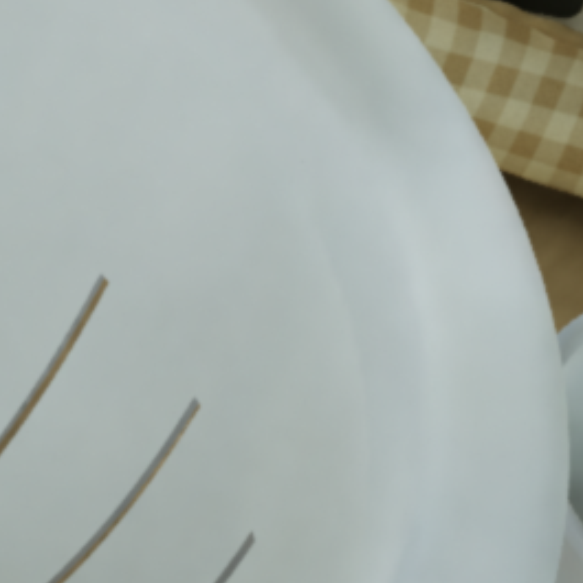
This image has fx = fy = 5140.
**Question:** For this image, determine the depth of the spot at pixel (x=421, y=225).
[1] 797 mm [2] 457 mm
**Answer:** 1

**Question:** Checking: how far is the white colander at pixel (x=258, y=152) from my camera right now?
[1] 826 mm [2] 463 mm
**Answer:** 1

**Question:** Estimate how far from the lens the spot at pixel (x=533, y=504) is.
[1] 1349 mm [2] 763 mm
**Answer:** 2

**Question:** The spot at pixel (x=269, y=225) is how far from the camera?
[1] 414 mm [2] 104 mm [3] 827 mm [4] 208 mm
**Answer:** 3

